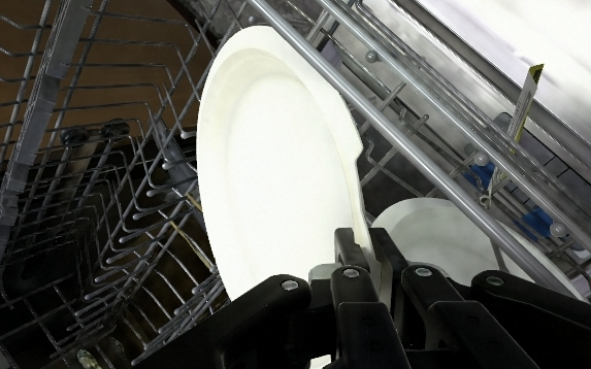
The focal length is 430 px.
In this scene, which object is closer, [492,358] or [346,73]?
[492,358]

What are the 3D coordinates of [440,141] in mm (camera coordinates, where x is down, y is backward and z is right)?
(-64, -645, 217)

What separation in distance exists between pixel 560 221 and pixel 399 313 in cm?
8.7

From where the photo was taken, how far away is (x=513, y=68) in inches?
23.11

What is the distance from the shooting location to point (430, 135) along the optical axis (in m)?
0.655

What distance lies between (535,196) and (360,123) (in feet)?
1.838

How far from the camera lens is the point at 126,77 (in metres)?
0.694

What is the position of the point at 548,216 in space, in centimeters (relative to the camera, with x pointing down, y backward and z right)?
(4.4, -59.0, 34.2)

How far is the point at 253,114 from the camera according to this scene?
9.45 inches

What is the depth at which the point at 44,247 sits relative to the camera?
1.807 ft

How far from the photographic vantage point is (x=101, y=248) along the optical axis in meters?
0.754

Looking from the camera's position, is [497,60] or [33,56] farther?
[497,60]

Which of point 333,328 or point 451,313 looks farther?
point 333,328

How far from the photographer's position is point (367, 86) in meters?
0.700

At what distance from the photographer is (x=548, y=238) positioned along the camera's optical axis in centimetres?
60.1

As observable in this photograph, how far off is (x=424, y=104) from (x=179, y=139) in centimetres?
39.4

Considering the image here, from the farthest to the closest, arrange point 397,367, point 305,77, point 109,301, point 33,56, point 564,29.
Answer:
point 109,301
point 564,29
point 33,56
point 305,77
point 397,367

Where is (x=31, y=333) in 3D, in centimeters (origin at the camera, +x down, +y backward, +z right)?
(28.3, -81.4, -50.2)

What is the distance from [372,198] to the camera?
2.450ft

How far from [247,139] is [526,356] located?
0.630 feet

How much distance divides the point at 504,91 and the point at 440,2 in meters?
0.156

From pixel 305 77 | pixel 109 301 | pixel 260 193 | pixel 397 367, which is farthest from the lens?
pixel 109 301

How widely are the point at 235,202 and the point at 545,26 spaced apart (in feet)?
1.646
